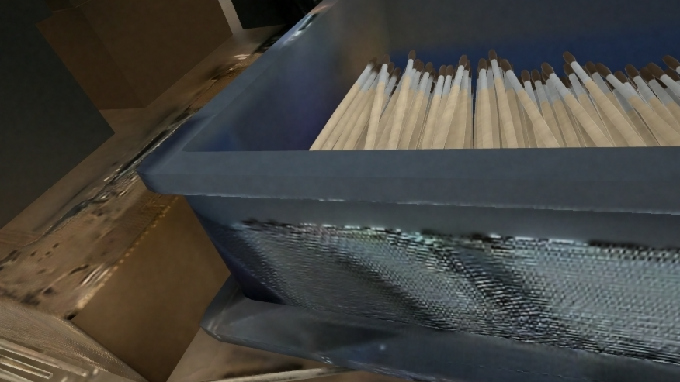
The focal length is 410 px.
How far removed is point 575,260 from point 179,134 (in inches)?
6.32

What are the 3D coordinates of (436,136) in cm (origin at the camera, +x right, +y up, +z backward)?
(5.6, 3.2, -23.5)

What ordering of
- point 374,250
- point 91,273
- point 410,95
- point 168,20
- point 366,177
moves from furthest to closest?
point 168,20 → point 410,95 → point 91,273 → point 374,250 → point 366,177

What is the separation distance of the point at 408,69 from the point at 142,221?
0.656 ft

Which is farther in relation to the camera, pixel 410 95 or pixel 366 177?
pixel 410 95

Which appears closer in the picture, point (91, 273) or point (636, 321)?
point (636, 321)

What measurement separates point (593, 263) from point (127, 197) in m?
0.226

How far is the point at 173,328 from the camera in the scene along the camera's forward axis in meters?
0.221

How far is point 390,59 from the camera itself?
1.218ft

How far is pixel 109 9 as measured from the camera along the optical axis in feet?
0.960

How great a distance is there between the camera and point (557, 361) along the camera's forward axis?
16.0 centimetres

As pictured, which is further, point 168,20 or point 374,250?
point 168,20

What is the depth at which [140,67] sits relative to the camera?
318mm

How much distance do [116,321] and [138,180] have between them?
0.085 m

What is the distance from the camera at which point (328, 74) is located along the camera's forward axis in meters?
0.271

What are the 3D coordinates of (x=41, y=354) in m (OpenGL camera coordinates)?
(-0.182, -0.100, -0.251)

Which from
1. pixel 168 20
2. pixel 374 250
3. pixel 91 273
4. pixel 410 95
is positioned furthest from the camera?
pixel 168 20

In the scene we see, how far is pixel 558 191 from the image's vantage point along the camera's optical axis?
10.4cm

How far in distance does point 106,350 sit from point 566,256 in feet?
0.652

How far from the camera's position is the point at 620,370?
0.151 meters

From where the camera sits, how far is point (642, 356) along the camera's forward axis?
15.0cm

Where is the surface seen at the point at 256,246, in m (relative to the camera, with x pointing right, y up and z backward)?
(-0.038, -0.025, -0.184)

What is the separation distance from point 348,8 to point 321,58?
53 millimetres
